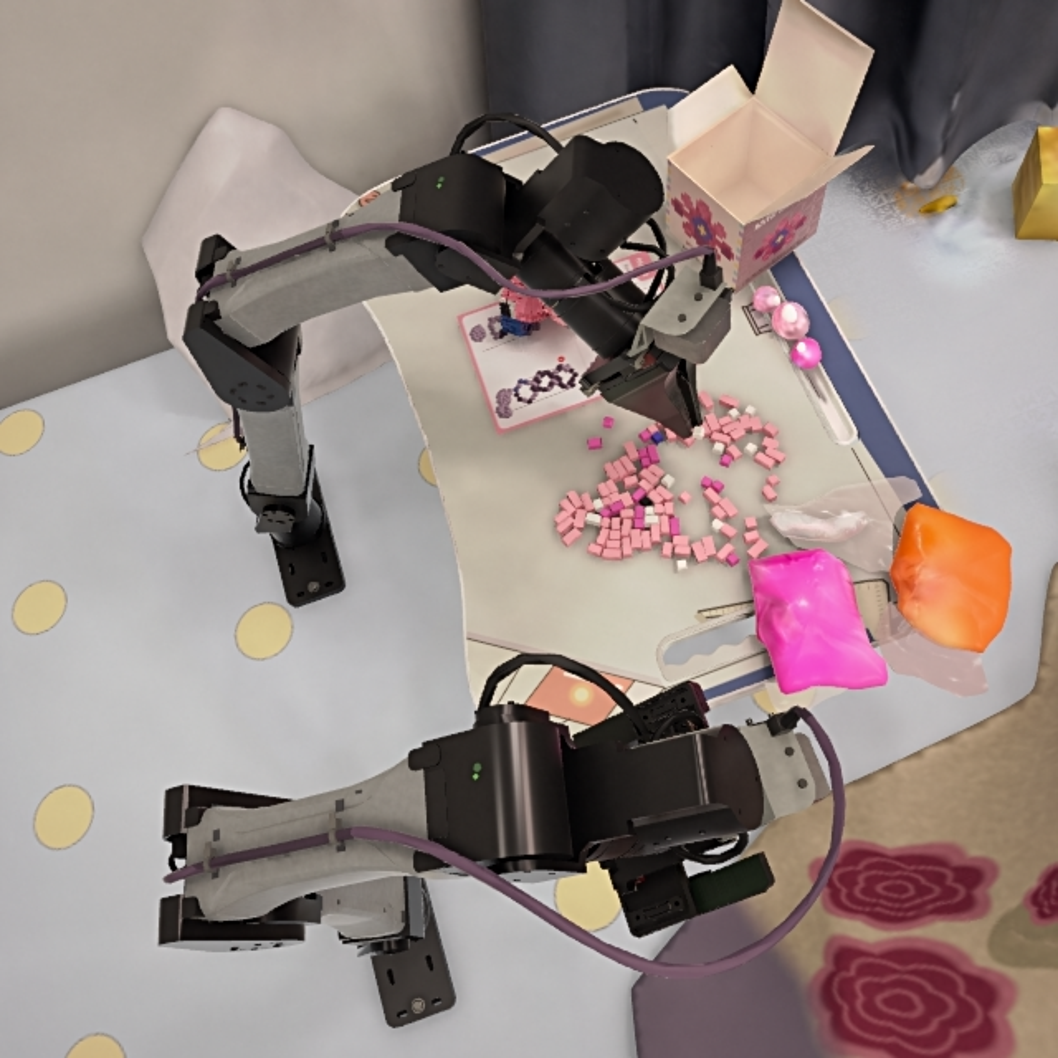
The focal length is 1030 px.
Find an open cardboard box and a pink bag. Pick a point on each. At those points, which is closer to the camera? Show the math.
Open cardboard box: pixel (719, 166), depth ≈ 96.8 cm
Pink bag: pixel (815, 650), depth ≈ 78.6 cm
Comparison: 78.6 < 96.8
Closer: pink bag
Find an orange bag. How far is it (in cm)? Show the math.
Pixel: (943, 645)
Edge pixels: (925, 680), (967, 519)
Span in the image = sqrt((967 - 925)^2 + (680 - 519)^2) = 166 px
Physical span ≈ 13.5 cm
Distance from the camera = focal length * physical span / span in the image = 1030 * 13.5 / 166 = 83.8 cm
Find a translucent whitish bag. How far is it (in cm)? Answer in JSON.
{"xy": [858, 529], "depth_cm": 83.1}
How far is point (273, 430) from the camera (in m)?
0.974
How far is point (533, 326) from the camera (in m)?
0.973
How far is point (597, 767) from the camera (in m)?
0.552
